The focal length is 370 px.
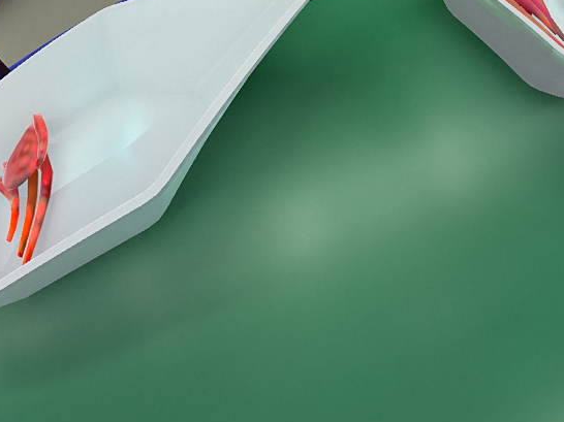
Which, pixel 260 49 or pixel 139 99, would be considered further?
pixel 139 99

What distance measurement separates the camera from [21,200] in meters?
0.099

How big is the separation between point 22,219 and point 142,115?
5.1 centimetres

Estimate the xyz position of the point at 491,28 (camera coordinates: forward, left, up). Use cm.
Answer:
(7.8, -5.7, 4.7)

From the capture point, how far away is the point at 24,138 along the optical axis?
0.097 metres

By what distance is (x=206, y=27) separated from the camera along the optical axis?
0.093 metres

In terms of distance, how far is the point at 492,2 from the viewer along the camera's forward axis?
2.65 inches

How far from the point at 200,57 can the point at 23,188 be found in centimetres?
7.4

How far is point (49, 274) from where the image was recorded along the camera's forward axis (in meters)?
0.071

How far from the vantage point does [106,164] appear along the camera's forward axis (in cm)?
9.6

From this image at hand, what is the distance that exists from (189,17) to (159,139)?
1.45 inches

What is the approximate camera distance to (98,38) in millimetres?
99

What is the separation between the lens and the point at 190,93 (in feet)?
0.332

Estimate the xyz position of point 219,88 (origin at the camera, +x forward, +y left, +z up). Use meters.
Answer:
(0.094, 0.017, 0.033)

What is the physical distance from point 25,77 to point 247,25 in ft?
0.255

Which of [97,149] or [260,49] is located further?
[97,149]

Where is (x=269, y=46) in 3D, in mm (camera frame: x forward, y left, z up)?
(69, 2, 33)

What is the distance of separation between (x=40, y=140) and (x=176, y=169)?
2.56 inches

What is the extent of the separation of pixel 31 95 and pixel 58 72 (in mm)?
13

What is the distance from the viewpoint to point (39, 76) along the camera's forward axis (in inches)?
3.86

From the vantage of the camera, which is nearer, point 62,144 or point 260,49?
point 260,49
